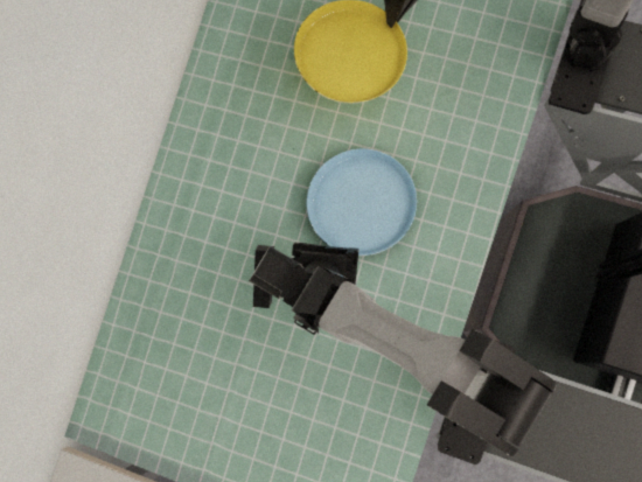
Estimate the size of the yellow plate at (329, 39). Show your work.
Physical size ~ 18.3 cm
Opposite edges: (294, 51), (407, 51)
Size in the image = 407 - 294 = 113 px
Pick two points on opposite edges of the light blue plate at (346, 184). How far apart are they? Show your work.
Physical size ~ 18.3 cm
Opposite edges: (307, 202), (416, 202)
Size in the image = 416 - 307 = 109 px
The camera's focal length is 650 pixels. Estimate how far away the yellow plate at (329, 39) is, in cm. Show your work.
Distance = focal length * physical size / size in the image = 650 * 18.3 / 113 = 105.3 cm
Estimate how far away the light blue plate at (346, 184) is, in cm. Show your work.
Distance = focal length * physical size / size in the image = 650 * 18.3 / 109 = 109.1 cm
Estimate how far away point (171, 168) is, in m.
1.177
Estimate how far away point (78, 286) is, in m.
1.031
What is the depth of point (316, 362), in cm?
111.0
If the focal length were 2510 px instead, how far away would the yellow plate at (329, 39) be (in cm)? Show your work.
Distance = focal length * physical size / size in the image = 2510 * 18.3 / 113 = 406.5 cm
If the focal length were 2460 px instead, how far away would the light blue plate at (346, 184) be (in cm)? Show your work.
Distance = focal length * physical size / size in the image = 2460 * 18.3 / 109 = 413.0 cm
